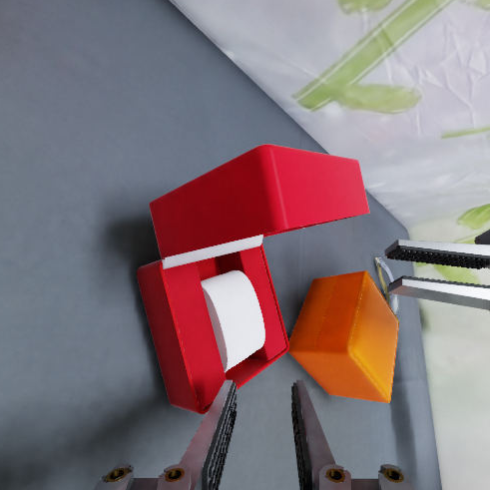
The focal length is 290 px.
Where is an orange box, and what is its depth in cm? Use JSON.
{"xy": [337, 309], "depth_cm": 30.0}
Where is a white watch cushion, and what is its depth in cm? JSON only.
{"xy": [243, 303], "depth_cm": 21.8}
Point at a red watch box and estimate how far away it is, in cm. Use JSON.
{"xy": [243, 187], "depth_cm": 12.6}
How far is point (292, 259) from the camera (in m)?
0.35
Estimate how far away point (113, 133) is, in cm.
21.6
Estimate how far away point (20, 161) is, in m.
0.17
